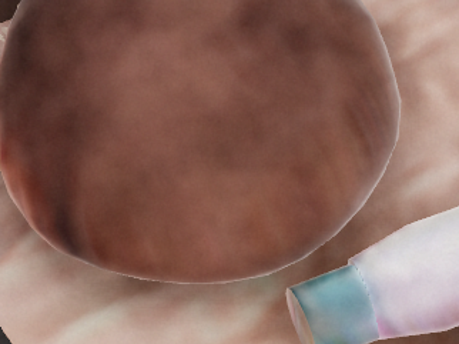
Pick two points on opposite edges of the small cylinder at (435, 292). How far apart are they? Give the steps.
Real span ≈ 1.9 cm
Endpoints: (411, 224), (448, 329)
Apparent span = √((448 - 411)² + (329 - 224)²) = 111 px
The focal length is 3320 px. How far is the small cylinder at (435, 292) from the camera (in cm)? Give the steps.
Depth = focal length × real span / apparent span = 3320 × 1.9 / 111 = 56.8 cm
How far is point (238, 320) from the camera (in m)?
0.565
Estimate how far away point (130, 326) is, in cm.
56.3
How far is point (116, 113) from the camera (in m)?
0.542
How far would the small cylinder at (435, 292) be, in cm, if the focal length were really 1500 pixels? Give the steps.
Depth = focal length × real span / apparent span = 1500 × 1.9 / 111 = 25.7 cm
